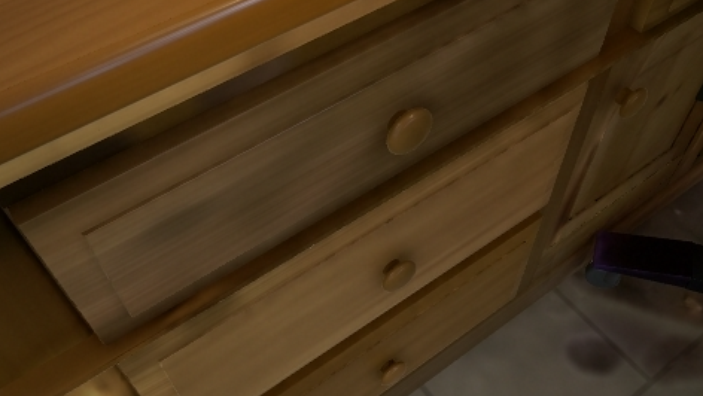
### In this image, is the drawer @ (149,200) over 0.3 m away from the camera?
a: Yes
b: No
a

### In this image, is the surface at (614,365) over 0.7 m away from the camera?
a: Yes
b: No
a

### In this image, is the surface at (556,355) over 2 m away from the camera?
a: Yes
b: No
b

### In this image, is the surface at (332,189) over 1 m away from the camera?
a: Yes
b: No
b

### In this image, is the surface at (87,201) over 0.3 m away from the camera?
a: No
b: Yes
b

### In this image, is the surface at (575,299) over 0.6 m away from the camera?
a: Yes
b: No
a

